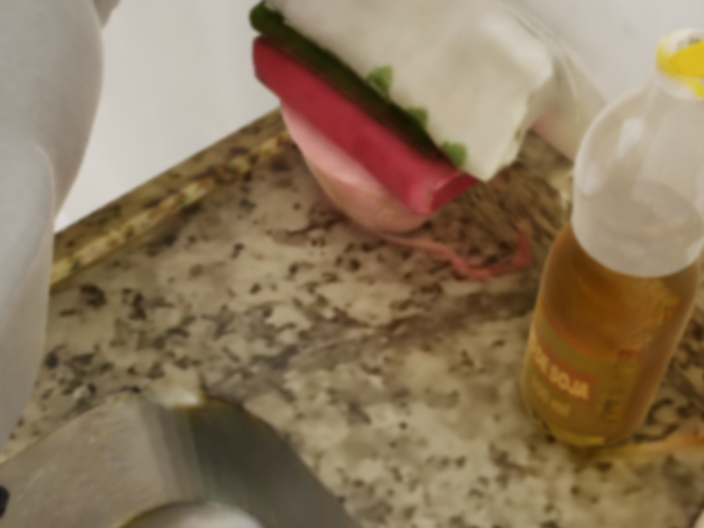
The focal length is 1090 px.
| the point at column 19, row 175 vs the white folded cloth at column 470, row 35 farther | white folded cloth at column 470, row 35 |
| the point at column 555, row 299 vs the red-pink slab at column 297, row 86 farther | red-pink slab at column 297, row 86 |
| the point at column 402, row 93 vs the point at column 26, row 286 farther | point at column 402, row 93 |
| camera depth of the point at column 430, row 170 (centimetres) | 56 |
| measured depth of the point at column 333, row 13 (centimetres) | 59 |
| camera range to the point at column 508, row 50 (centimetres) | 54 |
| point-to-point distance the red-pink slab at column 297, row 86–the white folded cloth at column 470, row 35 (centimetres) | 11 |
